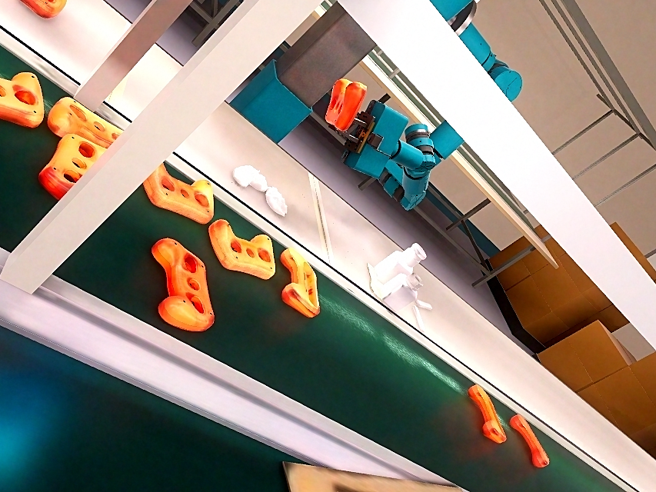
Operator: I need to know if point <320, 274> is closer than 0.6 meters to the camera.
Robot: Nope.
Operator: How far away from the viewer does point <108, 417> sit? Answer in m.
Robot: 0.611 meters.
Operator: Not the pixel distance, the real one: how far is point <337, 108> from point <466, 443>? Answer in m.
Robot: 0.779 meters.
